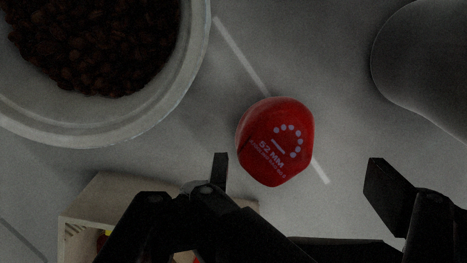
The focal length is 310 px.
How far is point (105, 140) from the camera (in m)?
0.18
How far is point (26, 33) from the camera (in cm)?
20.3
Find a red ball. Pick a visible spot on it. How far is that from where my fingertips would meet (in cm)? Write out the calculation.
Where the fingertips would meet: at (292, 165), depth ≈ 17.2 cm
Red ball: at (270, 160), depth ≈ 19.4 cm
Ahead = object depth - fingertip depth = 19.4 - 17.2 = 2.2 cm
Right of the fingertips ≈ -1.0 cm
Down from the fingertips ≈ 0.0 cm
Total distance = √(ahead² + right² + down²) = √(2.2² + (-1.0)² + 0.0²) = 2.4 cm
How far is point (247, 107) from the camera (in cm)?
23.2
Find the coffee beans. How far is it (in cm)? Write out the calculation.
Pixel: (119, 38)
Edge pixels: (78, 49), (133, 32)
Size in the image = √((133 - 78)² + (49 - 32)²) = 58 px
Physical size ≈ 3.8 cm
Depth = focal length × physical size / size in the image = 310 × 3.8 / 58 = 20.3 cm
